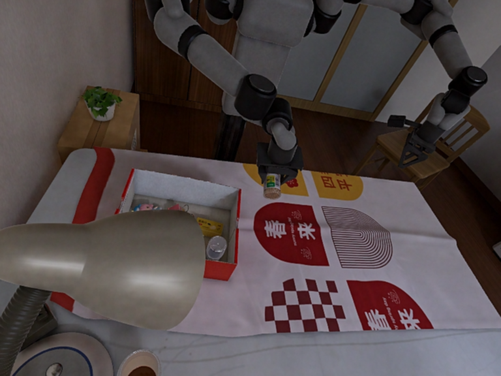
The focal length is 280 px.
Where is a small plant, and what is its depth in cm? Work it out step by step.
Position in the image: (106, 108)
Endpoints: (90, 112), (110, 92)
Apparent size = √((110 - 90)² + (112 - 92)²) = 28 px
Physical size ≈ 9.6 cm
Distance from the camera = focal length × physical size / apparent size = 280 × 9.6 / 28 = 96.0 cm
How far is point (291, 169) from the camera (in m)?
0.612
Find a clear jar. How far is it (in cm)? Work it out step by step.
Position in the image: (214, 247)
Endpoints: (212, 259), (220, 236)
Apparent size = √((220 - 212)² + (259 - 236)²) = 24 px
Physical size ≈ 5.7 cm
Distance from the camera = focal length × physical size / apparent size = 280 × 5.7 / 24 = 66.5 cm
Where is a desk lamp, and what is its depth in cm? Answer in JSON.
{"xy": [162, 279], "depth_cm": 26.2}
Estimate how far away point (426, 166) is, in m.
1.890
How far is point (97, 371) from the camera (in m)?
0.459
